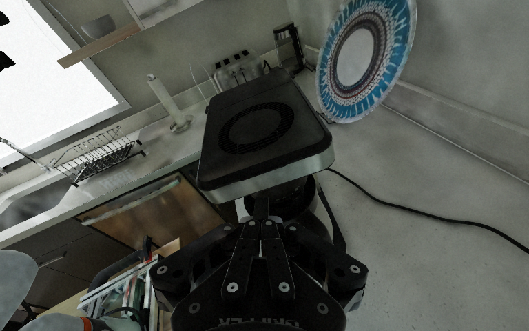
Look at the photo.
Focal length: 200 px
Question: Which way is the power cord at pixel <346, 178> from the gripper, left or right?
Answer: right

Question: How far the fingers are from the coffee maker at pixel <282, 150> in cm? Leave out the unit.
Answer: 6.7

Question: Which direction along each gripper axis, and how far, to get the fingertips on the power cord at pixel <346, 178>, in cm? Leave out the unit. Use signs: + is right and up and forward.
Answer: +21.9, -11.1, +31.0

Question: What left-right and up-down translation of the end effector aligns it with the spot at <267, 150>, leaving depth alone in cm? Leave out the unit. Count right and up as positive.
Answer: +0.6, +4.3

